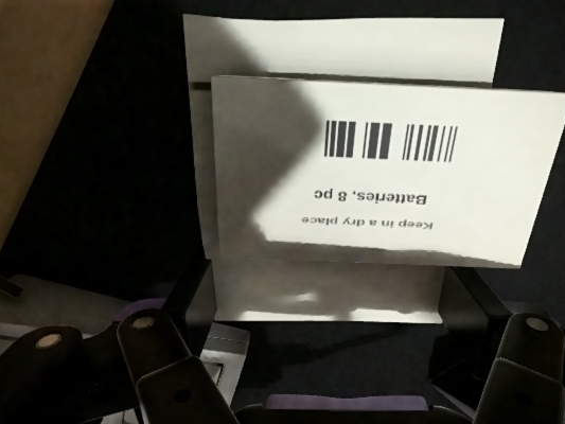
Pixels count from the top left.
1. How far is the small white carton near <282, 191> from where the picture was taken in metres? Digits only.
0.093
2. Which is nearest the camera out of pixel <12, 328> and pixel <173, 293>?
pixel <173, 293>
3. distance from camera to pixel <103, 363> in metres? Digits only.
0.082
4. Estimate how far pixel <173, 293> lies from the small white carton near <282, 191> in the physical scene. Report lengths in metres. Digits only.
0.043
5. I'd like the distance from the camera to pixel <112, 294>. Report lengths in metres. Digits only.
0.178
